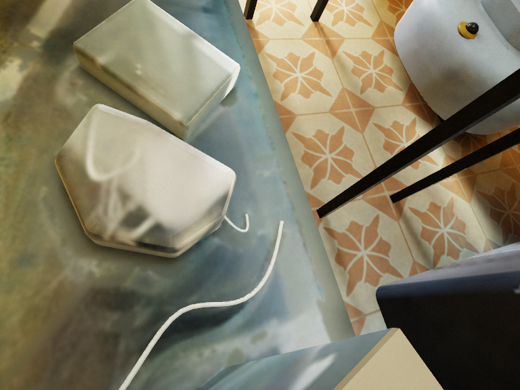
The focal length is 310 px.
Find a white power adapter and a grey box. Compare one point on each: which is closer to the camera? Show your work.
White power adapter: at (159, 200), depth ~ 31.3 cm
Grey box: at (177, 58), depth ~ 38.8 cm
Compare the depths: 31.3 < 38.8
Answer: white power adapter
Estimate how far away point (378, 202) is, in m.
0.93
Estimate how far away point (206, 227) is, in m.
0.32
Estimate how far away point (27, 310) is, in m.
0.29
